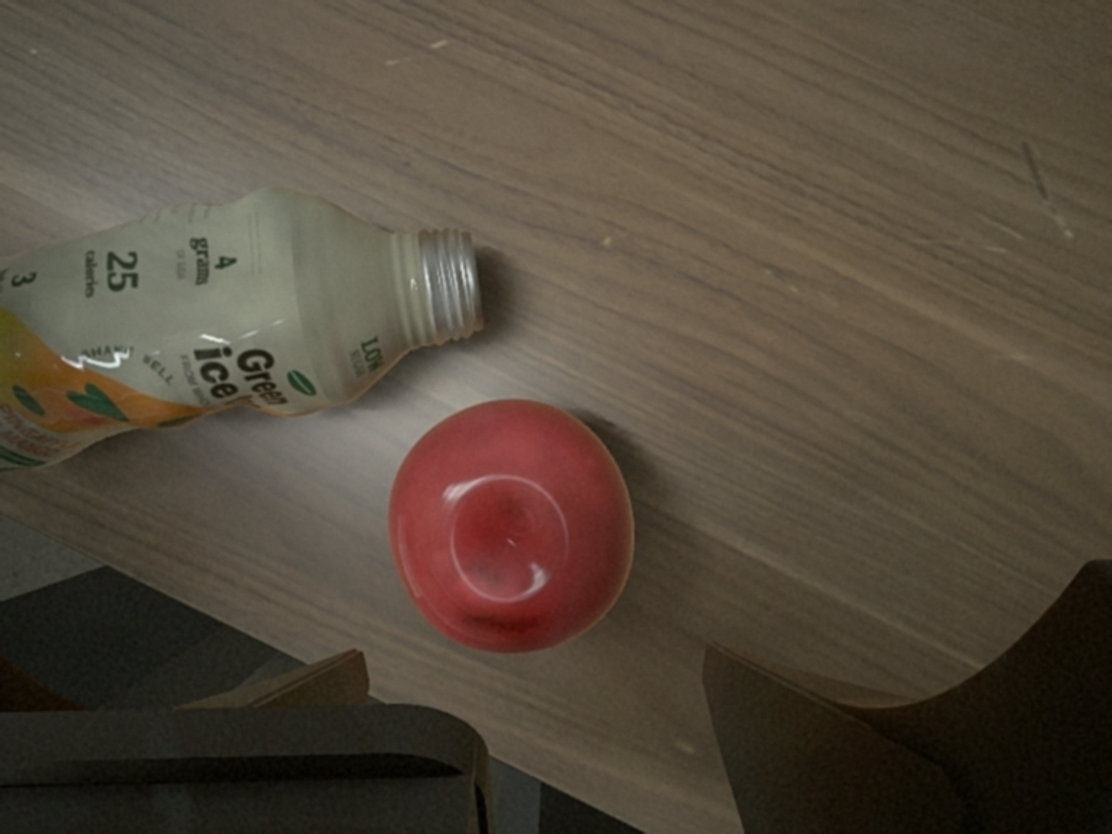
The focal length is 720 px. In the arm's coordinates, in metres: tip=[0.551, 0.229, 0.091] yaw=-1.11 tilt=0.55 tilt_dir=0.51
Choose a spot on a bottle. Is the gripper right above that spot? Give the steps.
Bottle: at (73, 325)
Spot straight below the gripper: (541, 611)
Gap right in the image ≈ -0.129 m
Gap up in the image ≈ 0.081 m
Image right, in the arm's axes = (cos(yaw), sin(yaw)) = (cos(-1.11), sin(-1.11)) = (0.445, -0.896)
Image up, in the arm's axes = (-sin(yaw), cos(yaw)) = (0.896, 0.445)
Move = gap right × image right + gap up × image up = -0.129 × (0.445, -0.896) + 0.081 × (0.896, 0.445) = (0.015, 0.152) m
Goal = tip + move = (0.551, 0.229) + (0.015, 0.152) = (0.566, 0.381) m
Distance to move = √(0.015² + 0.152²) = 0.153 m
Lined up (within 0.02 m)? 0.153 ≥ 0.02, so no
